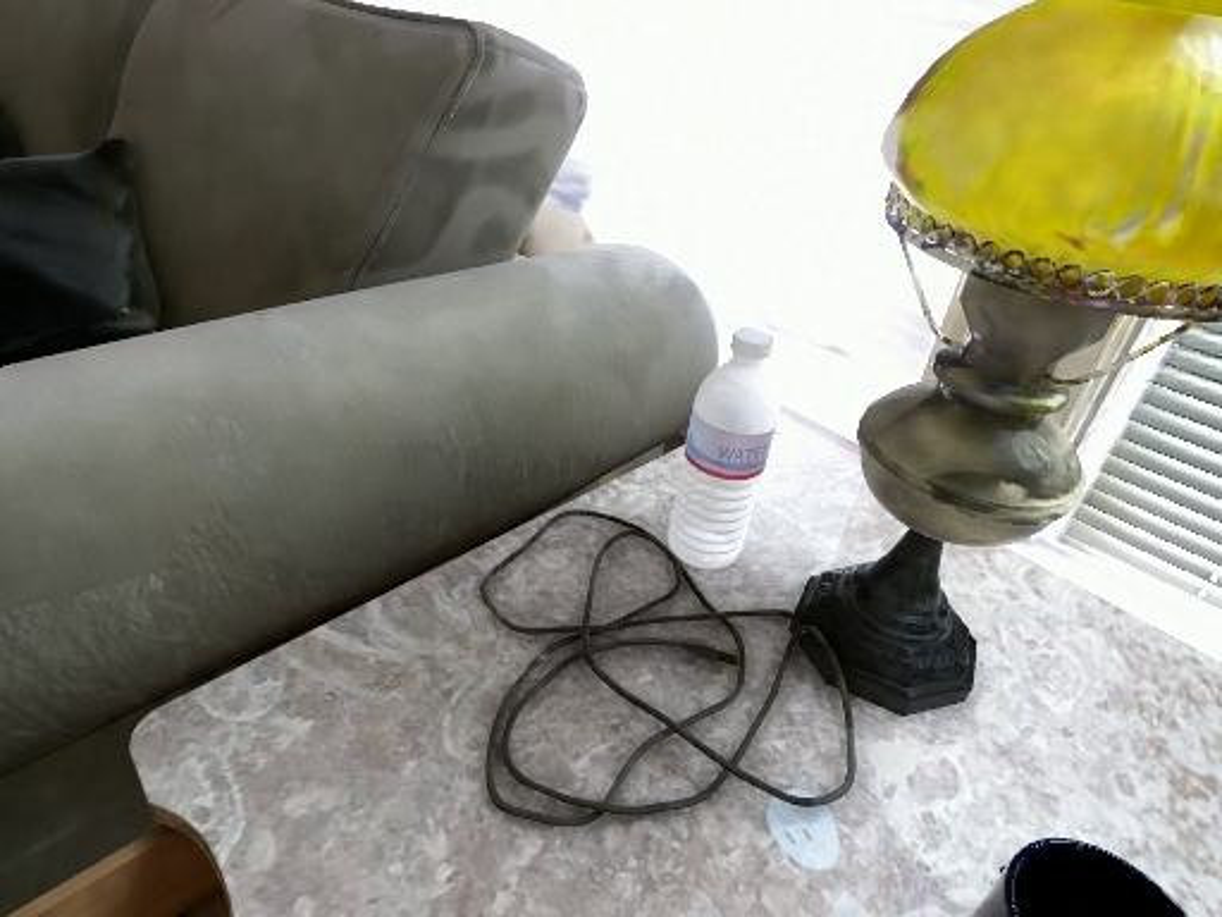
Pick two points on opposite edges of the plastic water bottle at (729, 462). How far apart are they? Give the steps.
Physical span ≈ 6.0 cm
Edges: (685, 452), (763, 470)
Span in the image = √((763 - 685)² + (470 - 452)²) = 80 px
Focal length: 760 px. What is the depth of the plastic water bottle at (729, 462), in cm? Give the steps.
Depth = focal length × physical span / span in the image = 760 × 6.0 / 80 = 57.0 cm
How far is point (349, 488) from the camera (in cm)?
51.0
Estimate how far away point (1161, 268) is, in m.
0.312
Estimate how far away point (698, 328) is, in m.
0.752
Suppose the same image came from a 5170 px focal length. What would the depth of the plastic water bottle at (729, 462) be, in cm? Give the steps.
Depth = focal length × physical span / span in the image = 5170 × 6.0 / 80 = 387.8 cm
